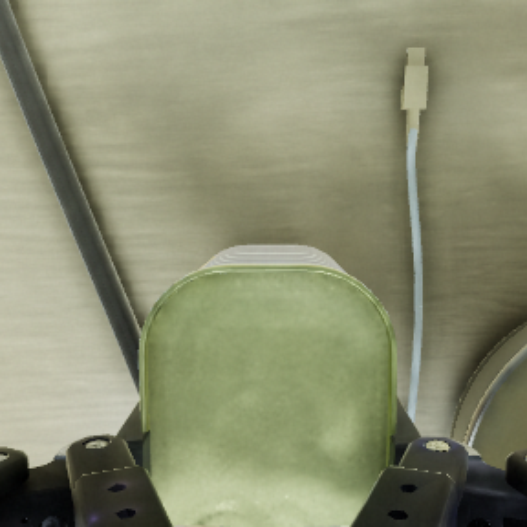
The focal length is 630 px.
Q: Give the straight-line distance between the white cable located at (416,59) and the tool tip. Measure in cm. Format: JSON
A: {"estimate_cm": 14.9}
